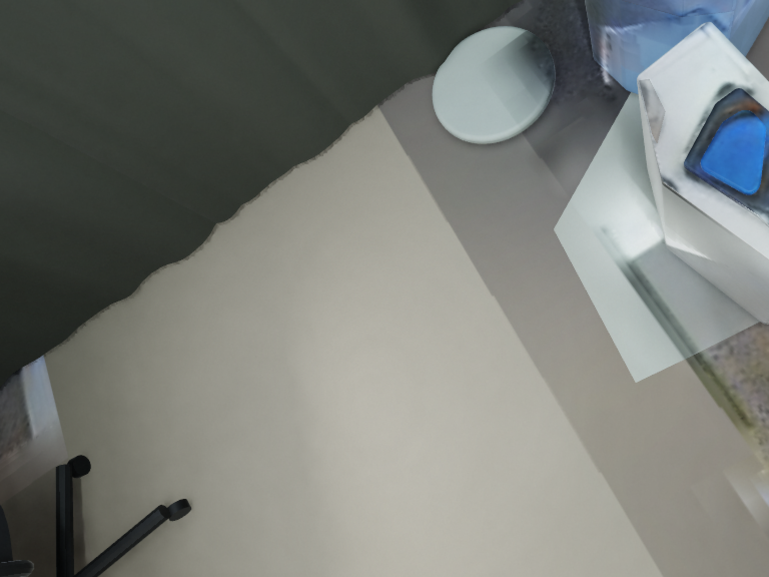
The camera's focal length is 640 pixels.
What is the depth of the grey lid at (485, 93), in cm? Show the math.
True span ≈ 29.8 cm
Endpoints: (448, 131), (540, 39)
Span in pixels = sqrt((540 - 448)^2 + (131 - 39)^2) = 130 px
Distance from the camera = focal length * true span / span in pixels = 640 * 29.8 / 130 = 146.7 cm
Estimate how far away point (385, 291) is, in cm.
153.3
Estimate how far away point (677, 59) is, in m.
1.015
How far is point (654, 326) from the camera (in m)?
1.282
